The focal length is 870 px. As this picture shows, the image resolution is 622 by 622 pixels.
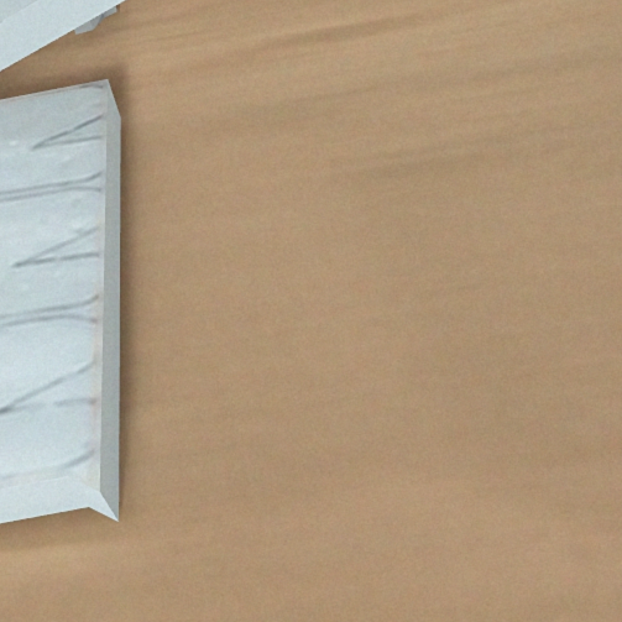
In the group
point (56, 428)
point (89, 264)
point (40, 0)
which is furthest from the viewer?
point (40, 0)

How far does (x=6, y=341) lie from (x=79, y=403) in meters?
0.024

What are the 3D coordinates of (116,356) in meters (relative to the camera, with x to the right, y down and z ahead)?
(-0.040, 0.009, 0.177)

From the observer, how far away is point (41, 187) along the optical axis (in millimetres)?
197

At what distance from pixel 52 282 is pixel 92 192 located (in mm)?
27

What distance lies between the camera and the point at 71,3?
0.777ft

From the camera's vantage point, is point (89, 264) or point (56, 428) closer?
point (56, 428)

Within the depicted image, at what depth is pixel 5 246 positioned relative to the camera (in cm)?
18.6

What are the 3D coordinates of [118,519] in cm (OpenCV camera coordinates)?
(-3.5, 3.8, 15.5)

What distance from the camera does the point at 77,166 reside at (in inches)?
7.90

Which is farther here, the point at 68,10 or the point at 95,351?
the point at 68,10

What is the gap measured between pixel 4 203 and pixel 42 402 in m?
0.058

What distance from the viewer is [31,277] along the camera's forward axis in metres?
0.180

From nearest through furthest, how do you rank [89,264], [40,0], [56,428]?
1. [56,428]
2. [89,264]
3. [40,0]

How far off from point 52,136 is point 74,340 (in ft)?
0.211

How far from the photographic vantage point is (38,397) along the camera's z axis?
16.0cm

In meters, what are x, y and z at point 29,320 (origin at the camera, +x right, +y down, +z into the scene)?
(-0.057, 0.002, 0.172)

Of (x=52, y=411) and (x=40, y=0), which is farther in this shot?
(x=40, y=0)

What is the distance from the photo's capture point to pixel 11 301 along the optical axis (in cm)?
17.6

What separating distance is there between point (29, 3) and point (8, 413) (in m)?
0.127

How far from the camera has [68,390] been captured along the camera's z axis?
0.160 metres

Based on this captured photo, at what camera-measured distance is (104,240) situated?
184 millimetres

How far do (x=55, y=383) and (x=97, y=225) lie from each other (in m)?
0.041
